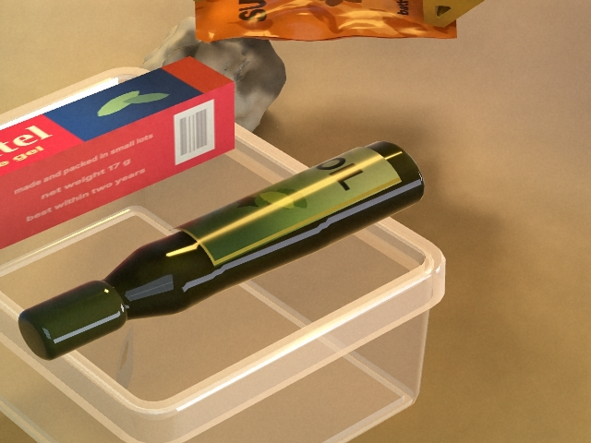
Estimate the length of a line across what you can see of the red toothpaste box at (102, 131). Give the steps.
Actual size ≈ 2.9 cm
Edge pixels: (87, 96), (129, 194)
Size in pixels = √((129 − 87)² + (194 − 96)²) = 107 px
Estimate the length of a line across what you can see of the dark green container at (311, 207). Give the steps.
Actual size ≈ 2.1 cm
Edge pixels: (247, 195), (279, 266)
Size in pixels = √((279 − 247)² + (266 − 195)²) = 78 px
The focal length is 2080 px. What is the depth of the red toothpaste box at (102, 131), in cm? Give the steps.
Distance = focal length × actual size ÷ size in pixels = 2080 × 2.9 ÷ 107 = 56.4 cm
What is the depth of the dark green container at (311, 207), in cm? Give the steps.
Distance = focal length × actual size ÷ size in pixels = 2080 × 2.1 ÷ 78 = 56.0 cm
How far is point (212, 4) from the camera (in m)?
0.642
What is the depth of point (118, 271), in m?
0.509
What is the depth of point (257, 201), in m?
0.526
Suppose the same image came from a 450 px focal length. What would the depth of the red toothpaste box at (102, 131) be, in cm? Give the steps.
Distance = focal length × actual size ÷ size in pixels = 450 × 2.9 ÷ 107 = 12.2 cm
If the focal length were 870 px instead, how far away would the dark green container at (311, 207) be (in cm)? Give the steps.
Distance = focal length × actual size ÷ size in pixels = 870 × 2.1 ÷ 78 = 23.4 cm
